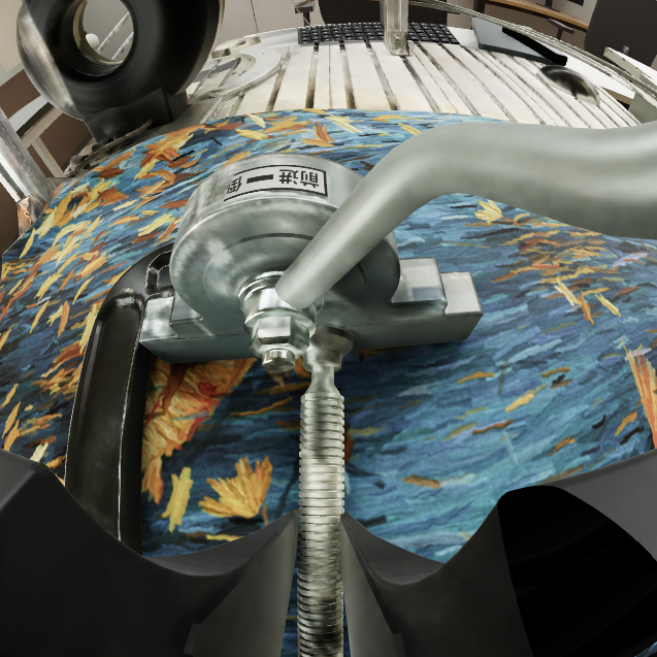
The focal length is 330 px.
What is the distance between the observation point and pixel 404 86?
28.3 centimetres

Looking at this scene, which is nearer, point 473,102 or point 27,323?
point 27,323

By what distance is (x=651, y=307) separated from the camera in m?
0.143

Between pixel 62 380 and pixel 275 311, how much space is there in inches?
6.61

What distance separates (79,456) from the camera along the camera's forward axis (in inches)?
4.75

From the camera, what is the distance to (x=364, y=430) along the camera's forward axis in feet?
0.437

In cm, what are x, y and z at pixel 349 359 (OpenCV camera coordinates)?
(0.9, 1.4, 14.8)

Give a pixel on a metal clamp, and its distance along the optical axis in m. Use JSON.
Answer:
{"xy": [302, 260], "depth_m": 0.077}

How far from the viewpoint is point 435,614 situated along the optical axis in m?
0.018

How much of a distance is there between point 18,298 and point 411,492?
0.321 meters

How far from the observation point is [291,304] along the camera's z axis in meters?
0.087

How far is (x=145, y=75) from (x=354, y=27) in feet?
1.354

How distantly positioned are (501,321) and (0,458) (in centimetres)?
17.5

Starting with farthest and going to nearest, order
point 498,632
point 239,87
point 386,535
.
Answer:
point 239,87, point 386,535, point 498,632

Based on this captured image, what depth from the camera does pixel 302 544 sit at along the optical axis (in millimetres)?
96

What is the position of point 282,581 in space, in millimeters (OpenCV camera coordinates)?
(-13, 70, 73)

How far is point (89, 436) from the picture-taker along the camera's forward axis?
0.411 feet

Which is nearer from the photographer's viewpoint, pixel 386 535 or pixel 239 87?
pixel 386 535
